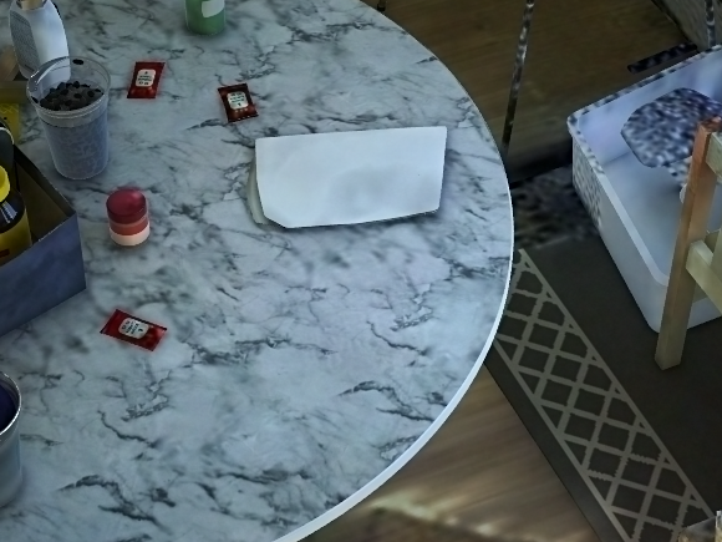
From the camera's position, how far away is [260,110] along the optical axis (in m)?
2.178

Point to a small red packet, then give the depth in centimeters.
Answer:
[237, 94], 218.9 centimeters

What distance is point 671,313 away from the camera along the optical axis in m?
2.771

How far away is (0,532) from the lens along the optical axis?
175.5 centimetres

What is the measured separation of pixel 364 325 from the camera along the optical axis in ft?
6.365

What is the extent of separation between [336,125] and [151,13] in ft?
1.045

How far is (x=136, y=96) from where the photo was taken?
219.2cm

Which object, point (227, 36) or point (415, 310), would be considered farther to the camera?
point (227, 36)

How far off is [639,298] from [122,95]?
109.0 centimetres

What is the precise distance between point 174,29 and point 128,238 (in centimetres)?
38.8

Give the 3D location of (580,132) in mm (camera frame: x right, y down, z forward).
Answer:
(370, -233, 3049)

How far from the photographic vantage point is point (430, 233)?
6.677 ft

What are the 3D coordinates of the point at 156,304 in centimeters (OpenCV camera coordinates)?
(-22.2, 3.6, 196.1)

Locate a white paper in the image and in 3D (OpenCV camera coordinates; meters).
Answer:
(366,168), at (0.006, -0.118, 2.093)

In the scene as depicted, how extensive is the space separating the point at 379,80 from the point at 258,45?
164 mm

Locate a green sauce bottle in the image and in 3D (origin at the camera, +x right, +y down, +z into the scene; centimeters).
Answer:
[197, 15], at (-20.3, -31.7, 224.7)

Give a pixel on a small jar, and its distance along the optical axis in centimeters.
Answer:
(126, 219), 198.1 centimeters

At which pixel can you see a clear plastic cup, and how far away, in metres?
[64,132], 2.026 metres

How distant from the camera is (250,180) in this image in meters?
2.093

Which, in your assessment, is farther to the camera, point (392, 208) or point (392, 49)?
point (392, 49)

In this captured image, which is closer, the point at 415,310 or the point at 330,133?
the point at 415,310

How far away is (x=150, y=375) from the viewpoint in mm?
1892
